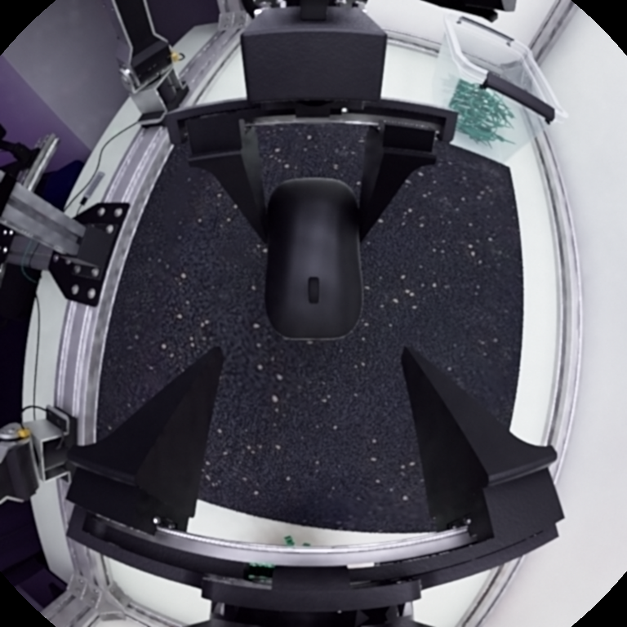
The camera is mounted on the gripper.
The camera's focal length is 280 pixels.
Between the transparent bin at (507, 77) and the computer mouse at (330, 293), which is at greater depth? The transparent bin
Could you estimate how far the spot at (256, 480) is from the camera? 300 mm
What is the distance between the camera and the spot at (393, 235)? 347 mm
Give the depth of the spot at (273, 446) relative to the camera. 307 mm
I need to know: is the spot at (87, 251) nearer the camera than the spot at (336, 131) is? Yes
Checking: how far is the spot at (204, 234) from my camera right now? 348 mm
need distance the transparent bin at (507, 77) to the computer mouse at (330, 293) 635 mm
